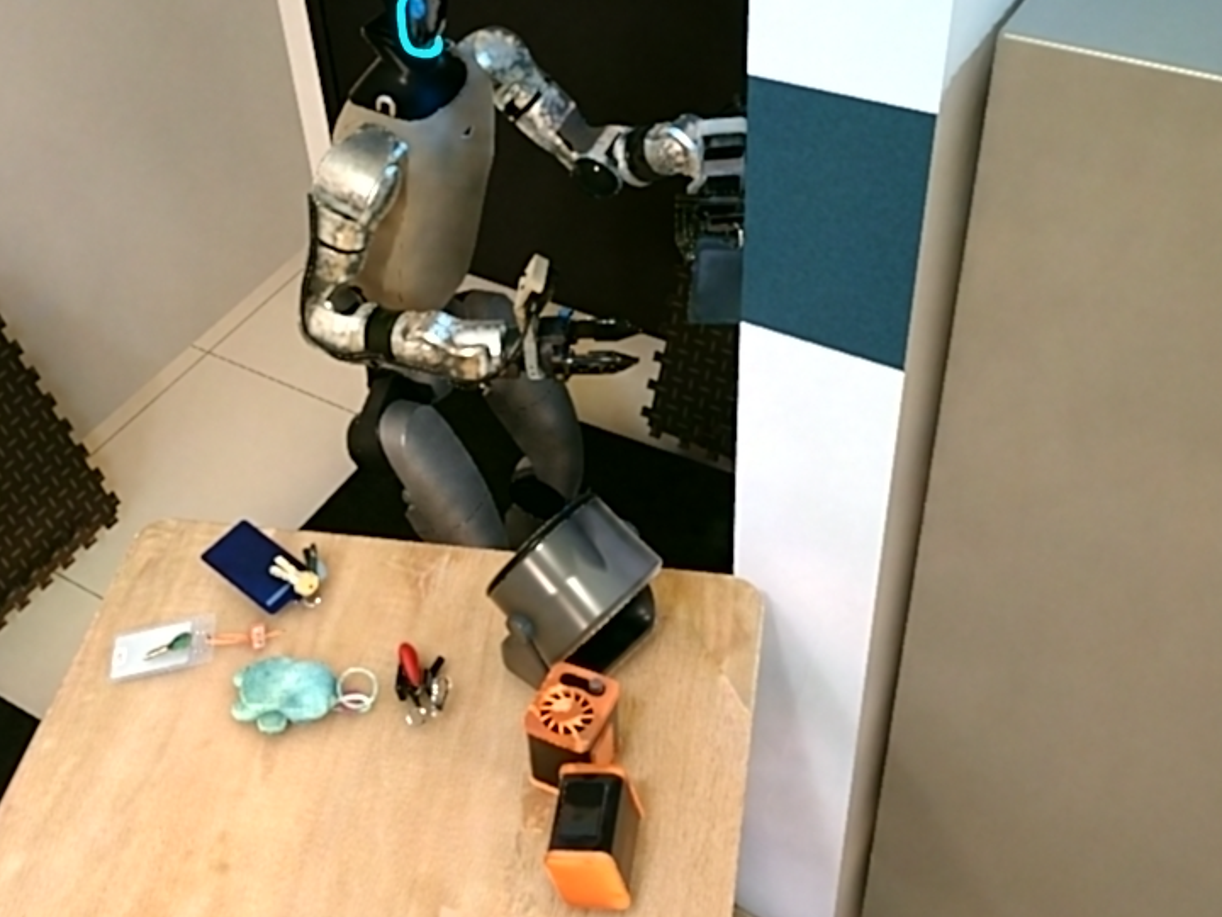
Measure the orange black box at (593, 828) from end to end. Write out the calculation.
Real size ≈ 12.2 cm
Endpoints: (582, 906), (604, 764)
Size in the image = √((604 - 582)² + (906 - 764)²) = 144 px
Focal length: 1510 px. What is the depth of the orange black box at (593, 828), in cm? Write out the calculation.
Depth = focal length × real size / size in the image = 1510 × 12.2 / 144 = 127.9 cm
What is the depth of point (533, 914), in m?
1.31
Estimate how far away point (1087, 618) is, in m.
1.36
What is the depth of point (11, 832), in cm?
144.3
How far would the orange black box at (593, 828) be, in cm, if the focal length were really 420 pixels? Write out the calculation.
Depth = focal length × real size / size in the image = 420 × 12.2 / 144 = 35.6 cm
